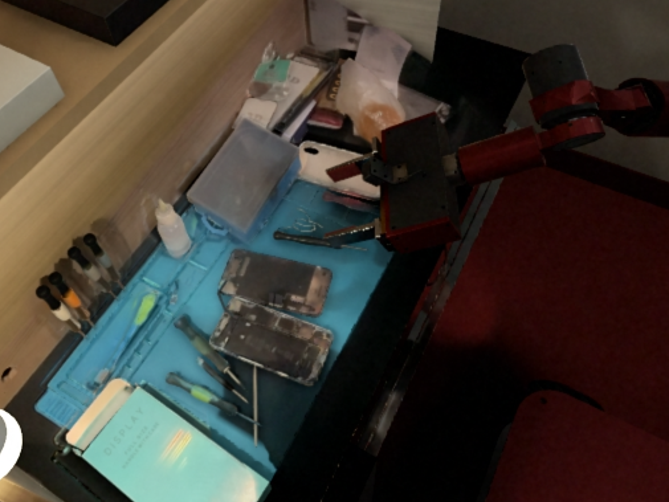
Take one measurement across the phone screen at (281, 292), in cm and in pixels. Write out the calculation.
Actual size ≈ 15.4 cm
Opposite edges: (220, 279), (324, 302)
Size in pixels = √((324 - 220)² + (302 - 279)²) = 107 px
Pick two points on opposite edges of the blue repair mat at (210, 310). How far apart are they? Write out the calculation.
Actual size ≈ 31.4 cm
Opposite edges: (136, 271), (328, 374)
Size in pixels = √((328 - 136)² + (374 - 271)²) = 218 px
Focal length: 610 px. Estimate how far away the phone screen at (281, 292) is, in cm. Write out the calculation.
Distance = focal length × actual size / size in pixels = 610 × 15.4 / 107 = 87.8 cm
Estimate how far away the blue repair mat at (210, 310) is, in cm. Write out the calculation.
Distance = focal length × actual size / size in pixels = 610 × 31.4 / 218 = 87.9 cm
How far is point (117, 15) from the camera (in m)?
0.472
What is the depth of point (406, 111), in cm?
106.5
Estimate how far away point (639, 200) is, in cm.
181.8
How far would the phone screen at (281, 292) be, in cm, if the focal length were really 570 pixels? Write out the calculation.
Distance = focal length × actual size / size in pixels = 570 × 15.4 / 107 = 82.0 cm
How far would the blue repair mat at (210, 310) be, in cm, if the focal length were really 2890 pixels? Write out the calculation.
Distance = focal length × actual size / size in pixels = 2890 × 31.4 / 218 = 416.3 cm
